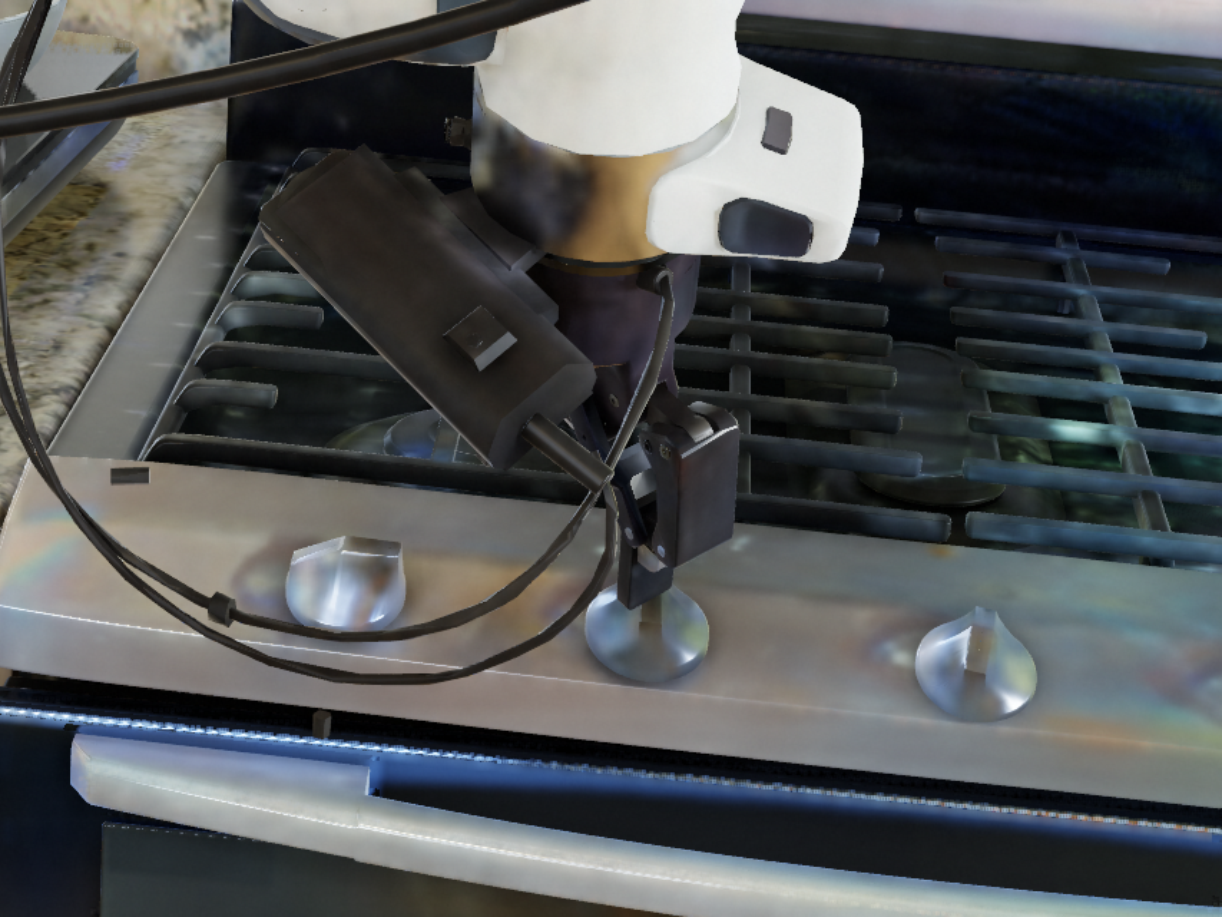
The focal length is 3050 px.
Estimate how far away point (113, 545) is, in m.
1.034
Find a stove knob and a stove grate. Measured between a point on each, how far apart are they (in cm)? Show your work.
Stove knob: at (330, 599), depth ≈ 117.7 cm
Stove grate: at (1149, 512), depth ≈ 128.7 cm
Difference in the image plane ≈ 34.1 cm
Depth difference = 128.7 - 117.7 = 11.0 cm
Distance = sqrt(difference in the image plane^2 + depth difference^2) = sqrt(34.1^2 + 11.0^2) = 35.8 cm
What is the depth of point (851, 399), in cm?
147.0
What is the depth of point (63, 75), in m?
1.636
